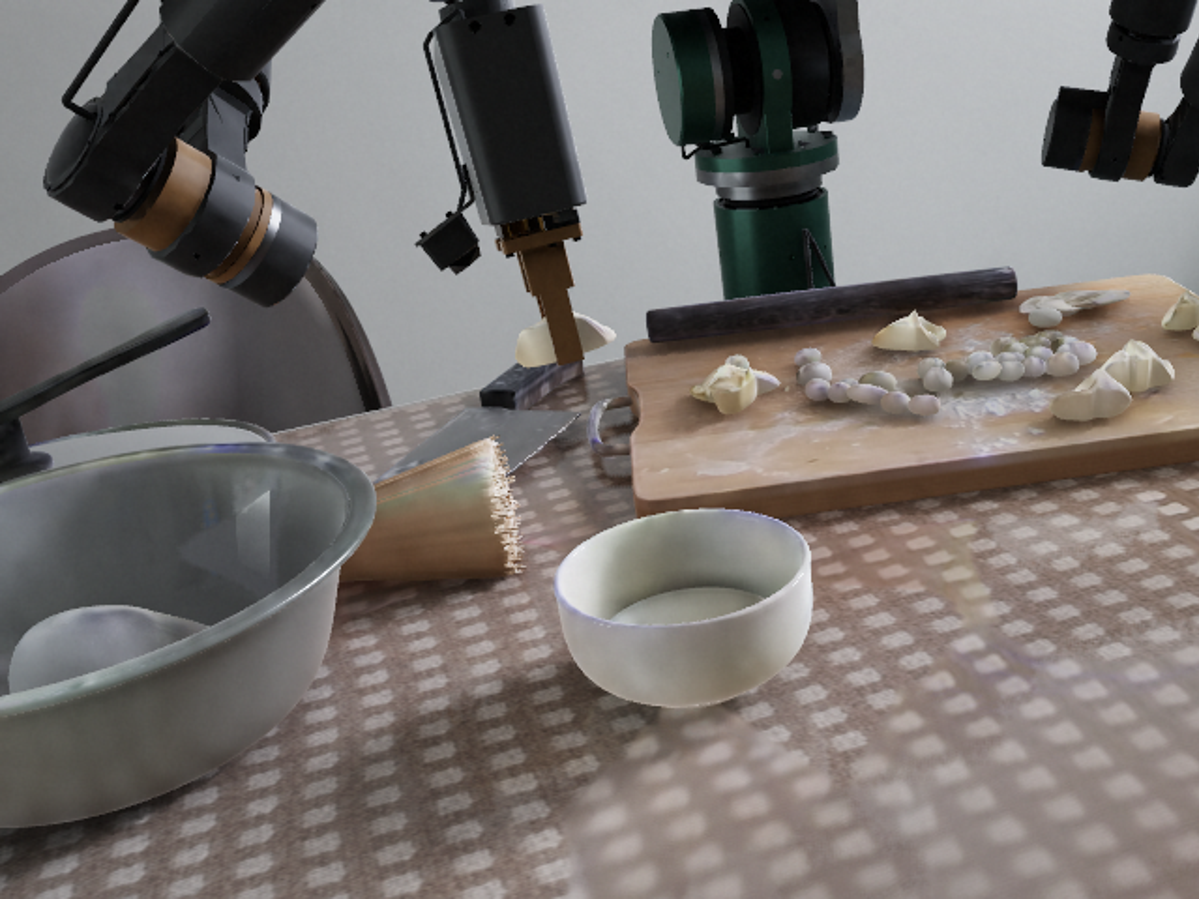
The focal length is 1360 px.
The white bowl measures 4.0 inches across.
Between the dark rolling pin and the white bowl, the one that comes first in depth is the white bowl.
